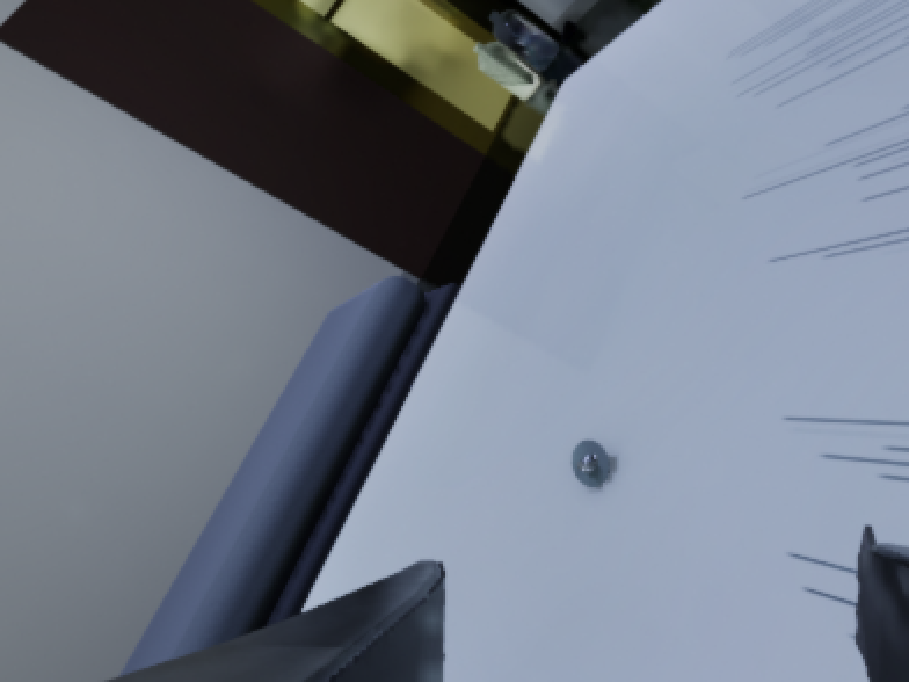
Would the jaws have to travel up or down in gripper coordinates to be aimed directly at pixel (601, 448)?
Down.
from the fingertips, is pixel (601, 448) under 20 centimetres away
Nope.
